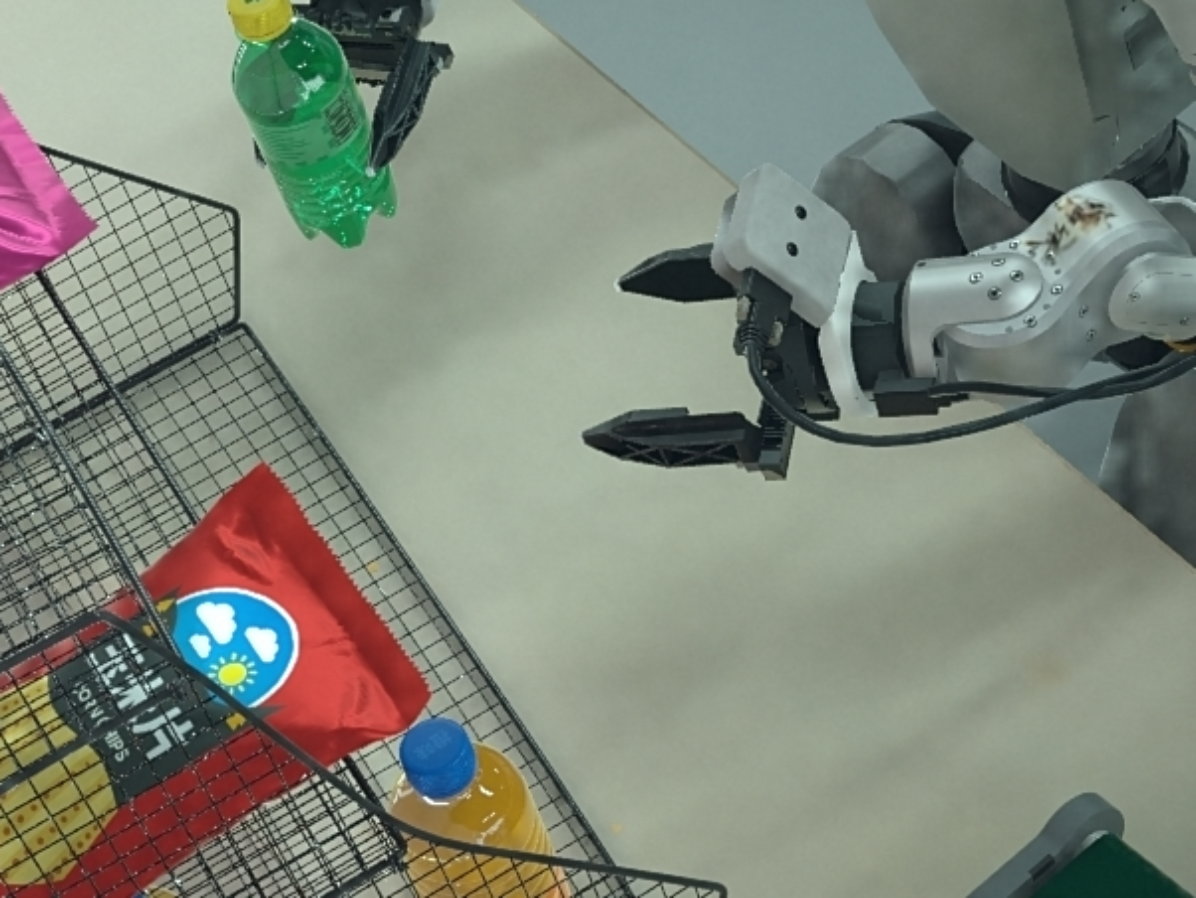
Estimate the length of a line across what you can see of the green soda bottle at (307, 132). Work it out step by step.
Physical size ≈ 5.7 cm
Edge pixels: (262, 153), (365, 106)
Apparent size = √((365 - 262)² + (153 - 106)²) = 113 px
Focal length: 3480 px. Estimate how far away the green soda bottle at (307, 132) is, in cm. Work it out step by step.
Depth = focal length · physical size / apparent size = 3480 · 5.7 / 113 = 175.5 cm
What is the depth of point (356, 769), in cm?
134.2
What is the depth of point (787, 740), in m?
1.560
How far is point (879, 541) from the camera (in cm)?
162.0
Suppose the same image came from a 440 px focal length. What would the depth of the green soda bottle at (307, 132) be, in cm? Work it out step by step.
Depth = focal length · physical size / apparent size = 440 · 5.7 / 113 = 22.2 cm
